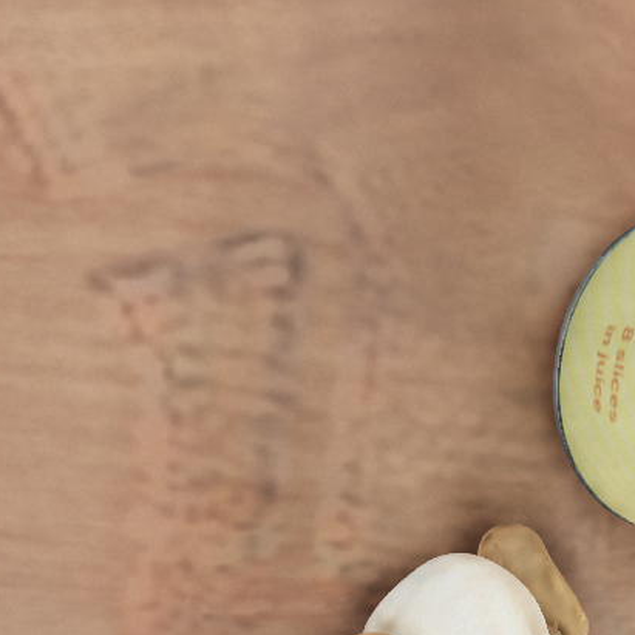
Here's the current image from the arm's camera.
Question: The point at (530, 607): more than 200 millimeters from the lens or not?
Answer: No

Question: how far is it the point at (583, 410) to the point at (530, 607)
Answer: About 34 millimeters, straight-line.

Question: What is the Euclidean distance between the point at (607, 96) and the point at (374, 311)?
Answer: My estimate is 58 millimeters.

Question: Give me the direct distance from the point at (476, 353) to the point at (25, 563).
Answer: About 83 millimeters apart.

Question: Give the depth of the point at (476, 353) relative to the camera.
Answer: About 137 millimeters from the camera.

